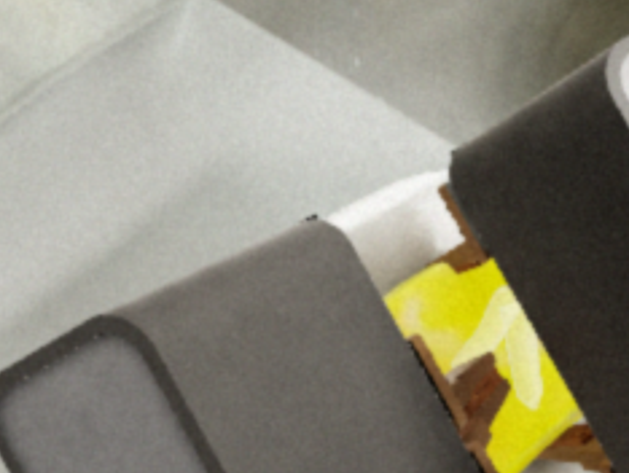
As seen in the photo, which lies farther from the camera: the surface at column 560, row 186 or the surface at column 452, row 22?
surface at column 452, row 22
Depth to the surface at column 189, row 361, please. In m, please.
0.202
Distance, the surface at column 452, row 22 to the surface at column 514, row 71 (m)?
0.050
